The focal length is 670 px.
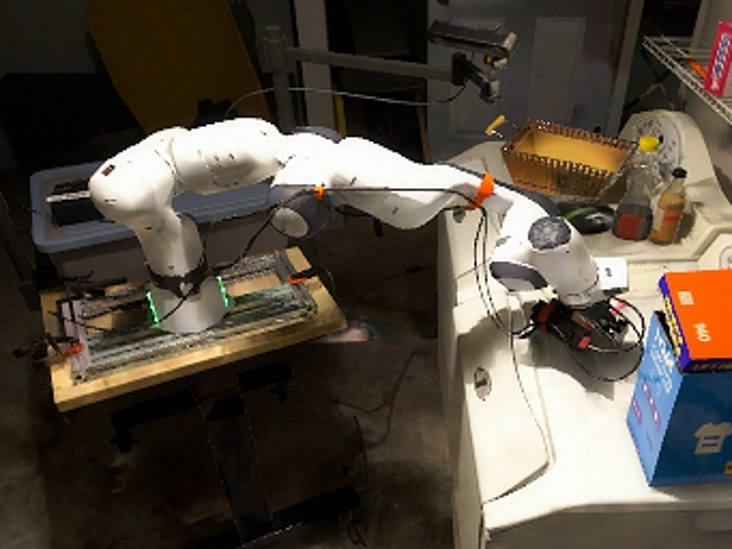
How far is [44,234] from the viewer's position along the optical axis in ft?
5.337

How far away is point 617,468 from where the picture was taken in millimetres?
1046

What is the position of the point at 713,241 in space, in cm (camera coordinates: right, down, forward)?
(81.9, -7.8, 152.7)

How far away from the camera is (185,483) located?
7.262 feet

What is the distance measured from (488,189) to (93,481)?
1.737 metres

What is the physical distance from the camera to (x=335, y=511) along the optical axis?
1.932 metres

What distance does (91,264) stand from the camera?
1654 millimetres

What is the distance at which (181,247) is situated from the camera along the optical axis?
54.68 inches

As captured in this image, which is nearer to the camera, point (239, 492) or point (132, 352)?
point (132, 352)

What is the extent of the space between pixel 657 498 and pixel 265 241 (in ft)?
3.773

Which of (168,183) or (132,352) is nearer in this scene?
(168,183)

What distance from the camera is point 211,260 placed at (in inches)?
69.35

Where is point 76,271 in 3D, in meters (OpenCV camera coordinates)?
(-0.658, 0.004, 1.651)

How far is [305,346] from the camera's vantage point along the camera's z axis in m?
2.753

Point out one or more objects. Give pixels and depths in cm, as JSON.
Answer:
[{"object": "white appliance", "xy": [499, 444], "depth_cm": 117.3}]

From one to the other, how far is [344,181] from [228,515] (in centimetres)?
138.4

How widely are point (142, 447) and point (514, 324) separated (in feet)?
4.956
